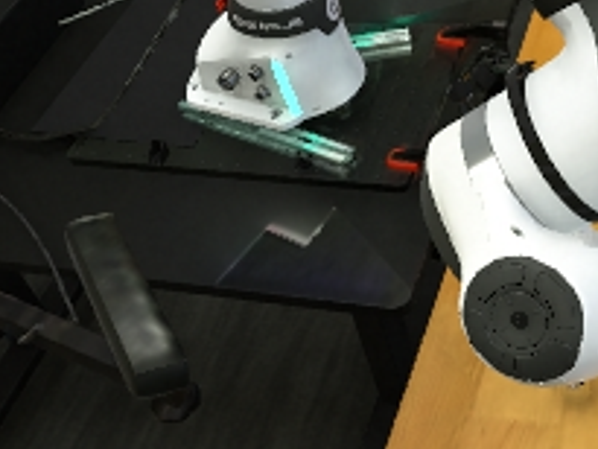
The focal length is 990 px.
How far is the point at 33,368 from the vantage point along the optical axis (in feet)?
6.640

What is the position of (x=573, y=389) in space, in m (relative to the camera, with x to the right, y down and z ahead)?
(0.236, 0.143, 0.832)

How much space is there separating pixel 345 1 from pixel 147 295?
897 millimetres

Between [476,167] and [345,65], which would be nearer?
[476,167]

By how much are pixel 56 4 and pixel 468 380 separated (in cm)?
92.6

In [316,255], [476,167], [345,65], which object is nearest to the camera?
[476,167]

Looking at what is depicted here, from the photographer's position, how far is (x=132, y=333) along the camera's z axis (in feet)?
1.950

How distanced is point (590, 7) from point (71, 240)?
368 mm

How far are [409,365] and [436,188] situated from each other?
116.1 cm

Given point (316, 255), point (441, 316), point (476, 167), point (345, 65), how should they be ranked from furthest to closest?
point (345, 65), point (316, 255), point (441, 316), point (476, 167)

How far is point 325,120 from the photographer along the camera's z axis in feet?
4.054

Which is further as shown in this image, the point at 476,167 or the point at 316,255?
the point at 316,255

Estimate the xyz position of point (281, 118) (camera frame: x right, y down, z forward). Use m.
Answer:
(-0.019, -0.125, 1.185)

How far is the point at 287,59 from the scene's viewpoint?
113.9cm

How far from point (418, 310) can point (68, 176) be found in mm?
789

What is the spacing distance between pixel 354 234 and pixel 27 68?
61.9 centimetres

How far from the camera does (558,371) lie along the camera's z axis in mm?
519

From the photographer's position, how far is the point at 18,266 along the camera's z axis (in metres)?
1.215

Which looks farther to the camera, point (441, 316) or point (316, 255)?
point (316, 255)

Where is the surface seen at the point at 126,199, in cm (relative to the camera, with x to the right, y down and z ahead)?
(-20.6, -2.9, 124.1)

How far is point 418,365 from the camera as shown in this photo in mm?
921

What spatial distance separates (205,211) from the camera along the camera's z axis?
1.192 meters

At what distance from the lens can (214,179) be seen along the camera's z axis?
1229 mm
